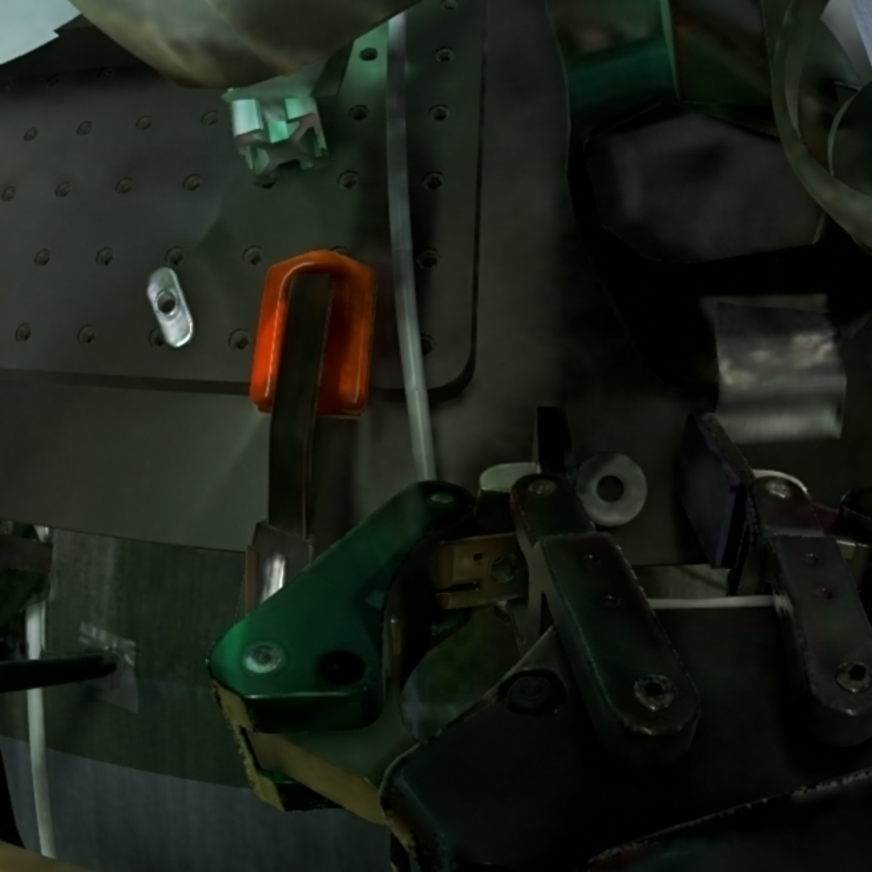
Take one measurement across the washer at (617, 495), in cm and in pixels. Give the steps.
Real span: about 2.0 cm
Edges: (595, 453), (630, 521)
Span in the image = sqrt((630 - 595)^2 + (521 - 453)^2) = 76 px
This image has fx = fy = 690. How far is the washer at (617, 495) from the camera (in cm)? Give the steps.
Depth = focal length * real span / span in the image = 690 * 2.0 / 76 = 18.2 cm
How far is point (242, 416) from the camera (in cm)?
18.2
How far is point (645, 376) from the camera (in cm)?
19.0
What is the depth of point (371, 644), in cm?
8.2
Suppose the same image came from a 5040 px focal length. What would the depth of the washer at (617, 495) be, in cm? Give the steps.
Depth = focal length * real span / span in the image = 5040 * 2.0 / 76 = 132.6 cm
